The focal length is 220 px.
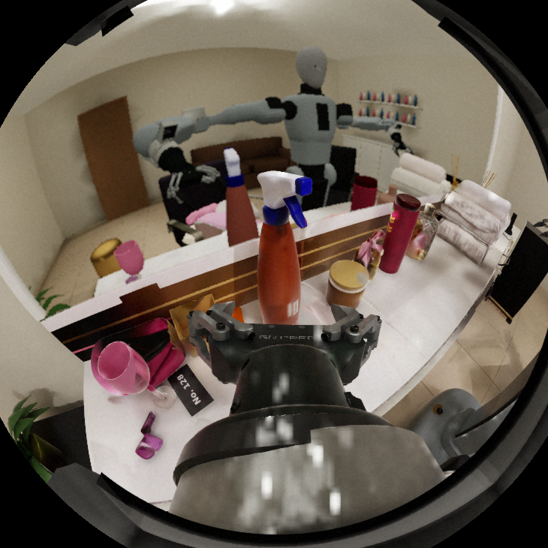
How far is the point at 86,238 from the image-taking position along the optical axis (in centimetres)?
21.5

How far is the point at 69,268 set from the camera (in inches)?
8.61

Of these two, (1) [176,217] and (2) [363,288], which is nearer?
(1) [176,217]

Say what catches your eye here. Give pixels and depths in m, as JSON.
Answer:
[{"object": "purple hair clip", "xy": [150, 446], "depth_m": 0.214}, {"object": "perfume bottle", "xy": [368, 257], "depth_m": 0.410}, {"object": "crimson cylindrical container", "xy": [401, 224], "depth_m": 0.393}, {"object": "rolled towel", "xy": [458, 212], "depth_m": 0.527}, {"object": "black card", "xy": [197, 395], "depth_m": 0.294}, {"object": "small brown jar", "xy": [353, 299], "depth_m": 0.379}]

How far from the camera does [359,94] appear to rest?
0.835 ft

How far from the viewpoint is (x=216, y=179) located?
0.866ft

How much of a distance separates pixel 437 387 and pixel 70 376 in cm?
176.4

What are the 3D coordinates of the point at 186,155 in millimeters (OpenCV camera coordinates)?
(-109, -146, 226)

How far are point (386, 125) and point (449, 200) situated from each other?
0.45 m

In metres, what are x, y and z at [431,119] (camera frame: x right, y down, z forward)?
(0.395, -0.391, 0.344)

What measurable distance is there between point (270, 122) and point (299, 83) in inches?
3.01

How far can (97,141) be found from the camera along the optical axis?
15.7 centimetres

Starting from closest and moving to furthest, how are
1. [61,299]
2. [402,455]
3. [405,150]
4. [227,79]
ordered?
[402,455] → [227,79] → [61,299] → [405,150]

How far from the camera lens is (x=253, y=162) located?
0.27m

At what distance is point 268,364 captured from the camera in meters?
0.08

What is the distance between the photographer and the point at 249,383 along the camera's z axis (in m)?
0.07

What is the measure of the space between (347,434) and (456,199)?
832mm

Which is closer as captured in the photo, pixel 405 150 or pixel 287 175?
pixel 287 175
